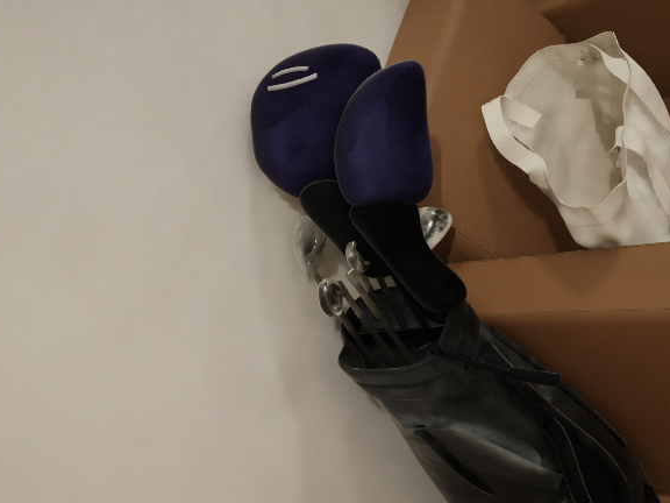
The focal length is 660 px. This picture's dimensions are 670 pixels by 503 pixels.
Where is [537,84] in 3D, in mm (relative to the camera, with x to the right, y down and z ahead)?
(317, -261, 1032)

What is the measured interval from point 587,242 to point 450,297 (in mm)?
197

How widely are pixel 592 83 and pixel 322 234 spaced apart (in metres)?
0.497

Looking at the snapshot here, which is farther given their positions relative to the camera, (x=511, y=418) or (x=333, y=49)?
(x=511, y=418)

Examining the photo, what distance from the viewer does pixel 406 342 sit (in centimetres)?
90.5

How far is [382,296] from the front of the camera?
964 millimetres

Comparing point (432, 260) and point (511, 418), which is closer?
point (432, 260)

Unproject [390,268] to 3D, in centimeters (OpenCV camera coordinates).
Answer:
(6.9, 2.1, 82.6)

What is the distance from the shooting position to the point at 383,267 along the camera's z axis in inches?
33.44

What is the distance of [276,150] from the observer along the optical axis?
80.9cm

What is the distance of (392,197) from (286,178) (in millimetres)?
148

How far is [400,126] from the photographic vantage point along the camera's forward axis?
713 mm

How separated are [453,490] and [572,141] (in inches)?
23.54

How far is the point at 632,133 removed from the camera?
0.820 metres

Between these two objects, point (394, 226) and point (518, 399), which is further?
point (518, 399)

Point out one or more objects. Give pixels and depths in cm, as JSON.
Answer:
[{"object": "iron club", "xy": [328, 300], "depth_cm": 82.9}, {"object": "cream tote bag", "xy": [619, 144], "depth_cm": 82.3}, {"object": "covered golf club", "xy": [375, 154], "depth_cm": 72.1}]

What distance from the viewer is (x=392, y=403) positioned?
0.869 metres

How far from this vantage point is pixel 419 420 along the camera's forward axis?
87.8 cm
